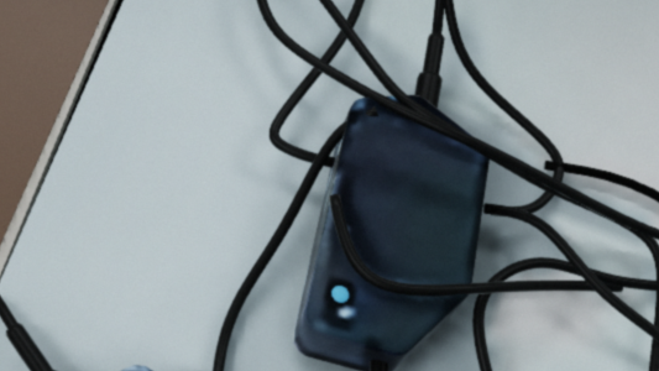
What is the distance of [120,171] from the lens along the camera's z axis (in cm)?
43.6

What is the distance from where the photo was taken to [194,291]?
1.383 feet

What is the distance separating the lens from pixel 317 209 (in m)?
0.444

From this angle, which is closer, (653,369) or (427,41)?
(653,369)

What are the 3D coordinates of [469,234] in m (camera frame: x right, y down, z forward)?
(0.048, 0.017, 0.417)

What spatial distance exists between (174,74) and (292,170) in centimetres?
5.8

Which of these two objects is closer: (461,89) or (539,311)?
(539,311)

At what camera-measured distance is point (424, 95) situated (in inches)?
17.73

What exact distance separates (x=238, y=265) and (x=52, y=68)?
10.2 cm

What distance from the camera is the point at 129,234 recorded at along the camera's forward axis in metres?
0.426

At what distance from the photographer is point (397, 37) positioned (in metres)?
0.484

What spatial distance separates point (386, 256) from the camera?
408 mm

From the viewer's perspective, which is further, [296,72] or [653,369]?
[296,72]

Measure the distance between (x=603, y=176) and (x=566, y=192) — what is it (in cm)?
3.5

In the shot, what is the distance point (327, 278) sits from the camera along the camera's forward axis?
1.313 feet

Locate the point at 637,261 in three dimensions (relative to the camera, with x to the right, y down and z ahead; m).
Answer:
(0.115, 0.029, 0.460)

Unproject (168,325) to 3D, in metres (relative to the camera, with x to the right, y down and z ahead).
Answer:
(-0.055, 0.048, 0.414)

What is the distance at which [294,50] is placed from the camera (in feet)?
1.483

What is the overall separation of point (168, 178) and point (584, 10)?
19.1cm

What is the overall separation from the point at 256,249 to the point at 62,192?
0.072m

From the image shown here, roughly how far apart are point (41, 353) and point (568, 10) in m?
0.257
